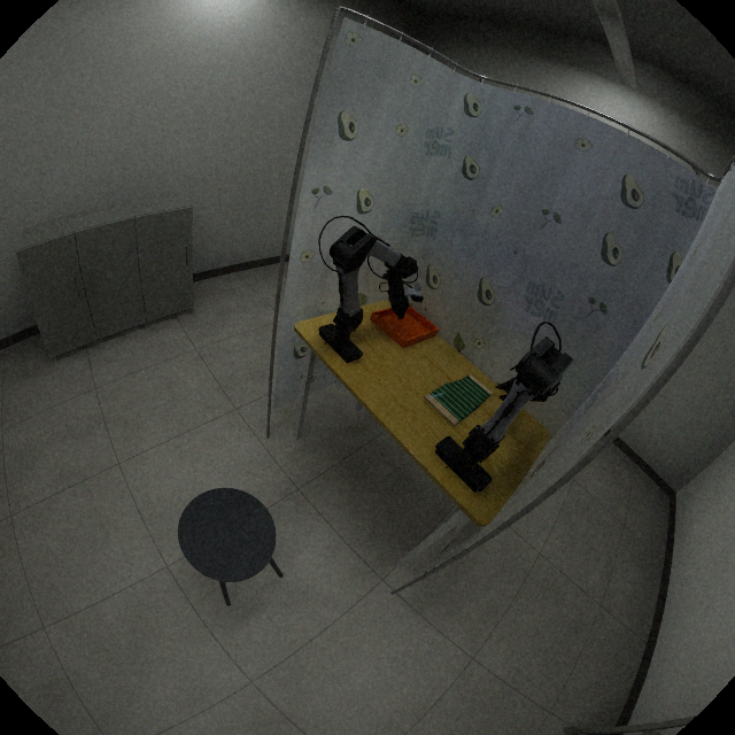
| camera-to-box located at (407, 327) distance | 1.45 meters |
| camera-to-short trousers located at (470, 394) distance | 1.21 meters |
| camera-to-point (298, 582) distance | 1.19 meters |
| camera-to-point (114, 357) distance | 1.76 meters |
